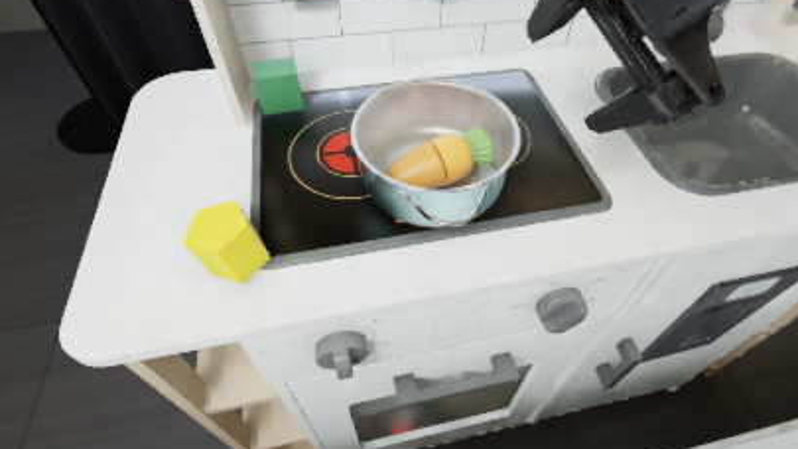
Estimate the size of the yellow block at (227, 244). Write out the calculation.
Real size ~ 5.5 cm
Edges: (199, 209), (252, 275)
Apparent size = sqrt((252 - 199)**2 + (275 - 209)**2) = 85 px
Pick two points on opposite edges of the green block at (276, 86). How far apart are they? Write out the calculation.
Real size ~ 4.7 cm
Edges: (271, 59), (282, 112)
Apparent size = sqrt((282 - 271)**2 + (112 - 59)**2) = 54 px
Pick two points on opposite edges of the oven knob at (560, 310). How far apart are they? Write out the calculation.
Real size ~ 3.9 cm
Edges: (540, 320), (583, 299)
Apparent size = sqrt((583 - 540)**2 + (320 - 299)**2) = 48 px
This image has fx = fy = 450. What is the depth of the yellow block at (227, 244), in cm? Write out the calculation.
Depth = focal length * real size / apparent size = 450 * 5.5 / 85 = 29.1 cm
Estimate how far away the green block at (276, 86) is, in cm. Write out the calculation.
Depth = focal length * real size / apparent size = 450 * 4.7 / 54 = 39.2 cm
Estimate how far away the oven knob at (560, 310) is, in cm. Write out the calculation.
Depth = focal length * real size / apparent size = 450 * 3.9 / 48 = 36.6 cm
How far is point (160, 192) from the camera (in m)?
0.351
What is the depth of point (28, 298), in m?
0.883
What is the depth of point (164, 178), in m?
0.360
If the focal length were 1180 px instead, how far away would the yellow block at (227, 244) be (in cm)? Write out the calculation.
Depth = focal length * real size / apparent size = 1180 * 5.5 / 85 = 76.4 cm
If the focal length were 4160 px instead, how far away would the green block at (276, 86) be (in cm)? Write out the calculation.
Depth = focal length * real size / apparent size = 4160 * 4.7 / 54 = 362.1 cm
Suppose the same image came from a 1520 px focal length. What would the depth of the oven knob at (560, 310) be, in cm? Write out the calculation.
Depth = focal length * real size / apparent size = 1520 * 3.9 / 48 = 123.5 cm
